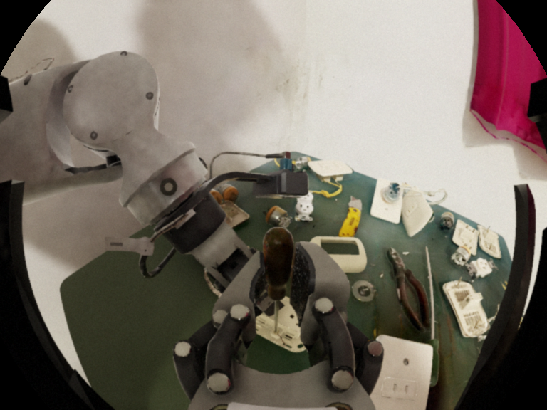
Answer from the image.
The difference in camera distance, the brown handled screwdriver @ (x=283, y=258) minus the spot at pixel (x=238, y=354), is 46 millimetres.
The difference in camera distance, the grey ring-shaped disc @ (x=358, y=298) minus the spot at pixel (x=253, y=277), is 145 millimetres.
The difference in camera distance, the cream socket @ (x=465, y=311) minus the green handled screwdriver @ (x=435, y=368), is 62 millimetres.
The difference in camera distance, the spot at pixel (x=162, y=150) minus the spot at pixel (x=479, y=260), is -126 millimetres.
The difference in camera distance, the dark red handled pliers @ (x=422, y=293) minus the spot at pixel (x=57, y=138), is 138 millimetres.
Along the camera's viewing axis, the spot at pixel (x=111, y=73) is 91 millimetres out.
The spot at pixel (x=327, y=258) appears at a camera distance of 93 millimetres.
